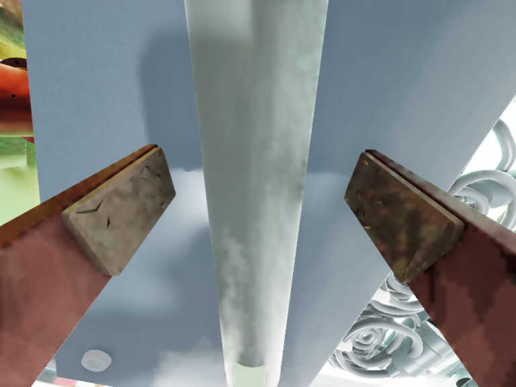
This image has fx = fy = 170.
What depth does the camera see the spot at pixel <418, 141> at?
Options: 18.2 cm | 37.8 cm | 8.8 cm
8.8 cm

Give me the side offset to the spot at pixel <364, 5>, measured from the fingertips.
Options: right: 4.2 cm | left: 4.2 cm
right: 4.2 cm

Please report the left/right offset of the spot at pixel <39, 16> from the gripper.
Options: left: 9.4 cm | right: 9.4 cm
left: 9.4 cm

